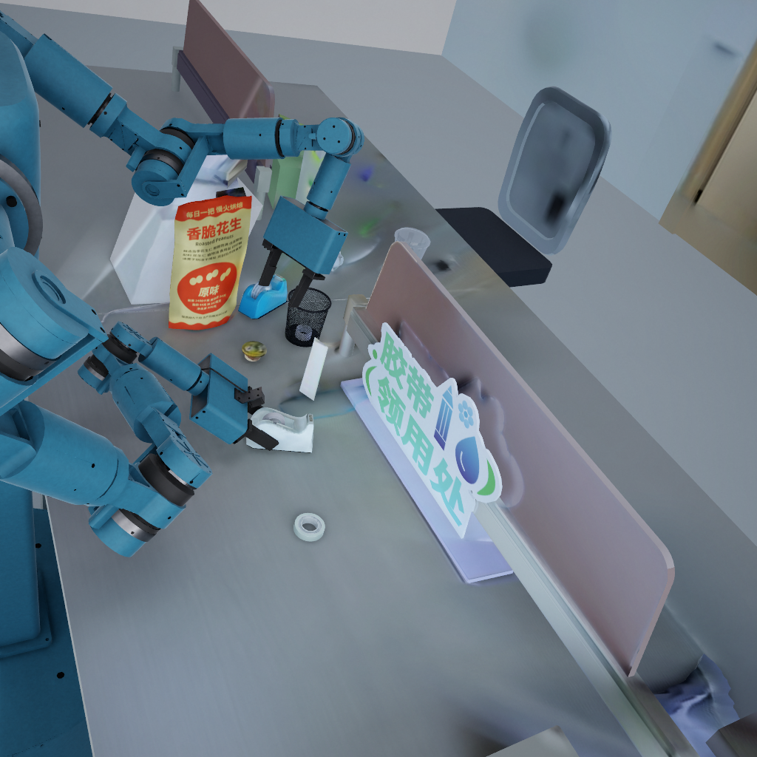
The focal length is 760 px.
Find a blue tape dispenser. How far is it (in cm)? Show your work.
Position in the image: (256, 312)
Edge pixels: (238, 311), (286, 283)
Apparent size = sqrt((286 - 238)^2 + (311 - 283)^2) = 56 px
Real size ≈ 12.5 cm
Distance from the camera = focal length * real size / apparent size = 760 * 12.5 / 56 = 169.6 cm
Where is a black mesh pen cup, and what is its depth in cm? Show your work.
Position in the image: (306, 344)
Edge pixels: (295, 345), (315, 289)
Apparent size = sqrt((315 - 295)^2 + (345 - 289)^2) = 59 px
Real size ≈ 12.6 cm
Distance from the camera = focal length * real size / apparent size = 760 * 12.6 / 59 = 162.3 cm
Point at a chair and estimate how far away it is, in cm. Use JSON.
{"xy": [539, 183], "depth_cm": 291.4}
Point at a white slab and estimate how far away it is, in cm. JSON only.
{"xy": [317, 356], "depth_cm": 139.8}
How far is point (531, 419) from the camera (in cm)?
110.1
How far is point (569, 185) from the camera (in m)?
2.784
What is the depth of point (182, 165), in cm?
128.5
